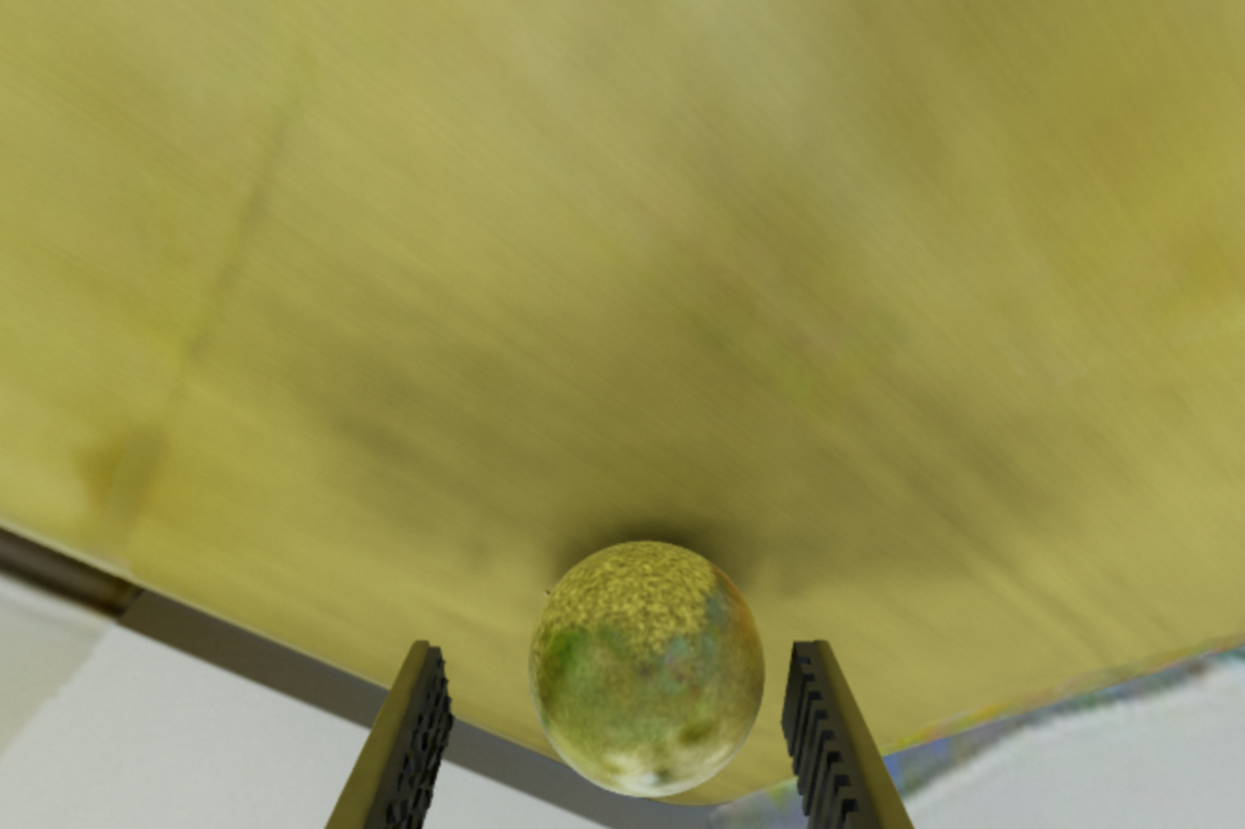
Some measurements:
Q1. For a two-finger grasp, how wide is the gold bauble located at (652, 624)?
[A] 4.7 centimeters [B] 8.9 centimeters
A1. [A] 4.7 centimeters

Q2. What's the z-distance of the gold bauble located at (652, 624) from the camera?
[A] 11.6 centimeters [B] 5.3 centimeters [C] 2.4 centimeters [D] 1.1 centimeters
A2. [A] 11.6 centimeters

